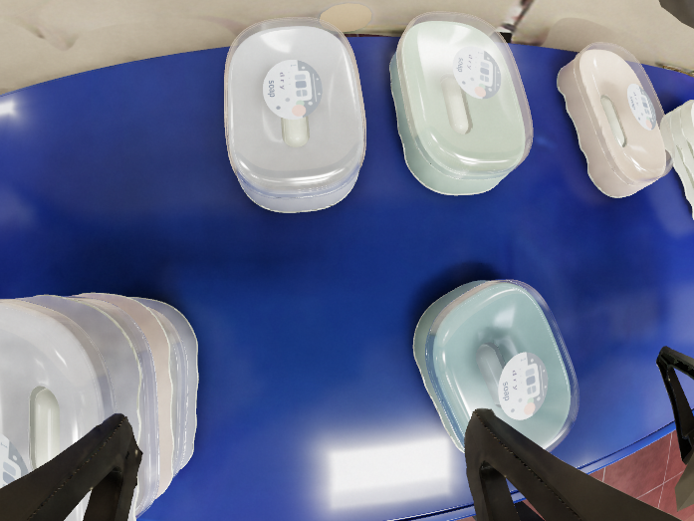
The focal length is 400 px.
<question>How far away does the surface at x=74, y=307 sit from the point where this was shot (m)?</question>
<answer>Approximately 0.145m.</answer>
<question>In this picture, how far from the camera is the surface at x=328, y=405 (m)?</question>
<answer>Roughly 0.264m from the viewpoint.</answer>
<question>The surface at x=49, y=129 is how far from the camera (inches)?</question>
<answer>Maybe 10.2in.</answer>
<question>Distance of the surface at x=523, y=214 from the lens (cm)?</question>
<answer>Roughly 29.3cm from the viewpoint.</answer>
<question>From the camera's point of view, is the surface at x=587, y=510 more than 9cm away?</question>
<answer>No.</answer>
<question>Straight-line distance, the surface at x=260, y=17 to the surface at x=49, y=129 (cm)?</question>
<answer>approx 20.9cm</answer>
